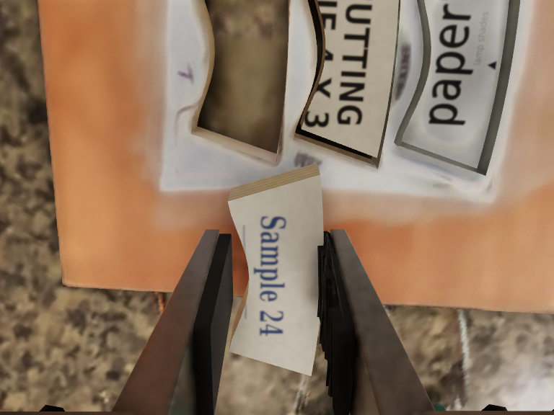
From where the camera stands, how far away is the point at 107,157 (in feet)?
0.508

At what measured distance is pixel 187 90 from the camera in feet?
0.488

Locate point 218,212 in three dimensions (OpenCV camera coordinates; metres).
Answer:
(-0.017, 0.002, 0.159)

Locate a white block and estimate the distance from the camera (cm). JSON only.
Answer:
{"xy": [262, 334], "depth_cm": 14.0}

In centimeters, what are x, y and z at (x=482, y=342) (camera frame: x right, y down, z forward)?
(6.9, 4.6, 18.5)

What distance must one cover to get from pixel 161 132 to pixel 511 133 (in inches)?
3.79

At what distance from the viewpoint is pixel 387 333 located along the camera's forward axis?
92 millimetres

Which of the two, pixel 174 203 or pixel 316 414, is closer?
pixel 174 203

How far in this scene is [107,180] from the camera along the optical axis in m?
0.157

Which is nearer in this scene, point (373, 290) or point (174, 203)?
point (373, 290)

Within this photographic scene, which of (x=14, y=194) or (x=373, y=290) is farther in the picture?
(x=14, y=194)

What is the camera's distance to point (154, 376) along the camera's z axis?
0.264 ft

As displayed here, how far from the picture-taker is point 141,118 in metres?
0.151

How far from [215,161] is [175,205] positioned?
0.059ft

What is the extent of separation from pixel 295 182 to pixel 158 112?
0.157 ft

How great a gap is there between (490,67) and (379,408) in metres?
0.105

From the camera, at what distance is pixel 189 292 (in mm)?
106

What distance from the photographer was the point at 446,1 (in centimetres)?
14.1
